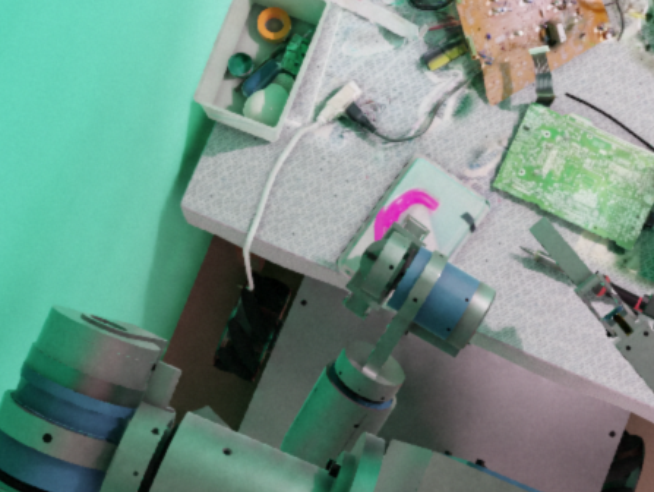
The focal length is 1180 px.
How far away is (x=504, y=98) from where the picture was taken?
144.7cm

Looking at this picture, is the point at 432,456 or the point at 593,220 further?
the point at 593,220

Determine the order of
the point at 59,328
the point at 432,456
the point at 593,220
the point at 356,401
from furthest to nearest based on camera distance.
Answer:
the point at 593,220, the point at 356,401, the point at 59,328, the point at 432,456

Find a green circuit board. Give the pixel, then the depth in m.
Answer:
(531, 170), 1.425 m

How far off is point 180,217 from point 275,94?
1.030 ft

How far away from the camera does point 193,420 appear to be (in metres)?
0.84

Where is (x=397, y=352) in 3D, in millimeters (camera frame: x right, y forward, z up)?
(109, 1833, -165)

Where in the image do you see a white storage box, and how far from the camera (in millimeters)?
[211,81], 1383 millimeters

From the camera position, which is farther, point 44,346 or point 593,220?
point 593,220

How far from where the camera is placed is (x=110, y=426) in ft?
2.72

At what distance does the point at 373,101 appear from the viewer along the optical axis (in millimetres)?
1439

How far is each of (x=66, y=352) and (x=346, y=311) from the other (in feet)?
3.43

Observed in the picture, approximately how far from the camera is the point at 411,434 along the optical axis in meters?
1.82

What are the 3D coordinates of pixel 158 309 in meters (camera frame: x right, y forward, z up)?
(-0.255, 1.795, -0.097)

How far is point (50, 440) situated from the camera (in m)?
0.80

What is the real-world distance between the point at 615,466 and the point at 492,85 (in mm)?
812

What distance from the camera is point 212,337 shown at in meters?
2.13

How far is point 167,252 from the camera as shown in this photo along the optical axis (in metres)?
1.65

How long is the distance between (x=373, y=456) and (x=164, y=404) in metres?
0.16
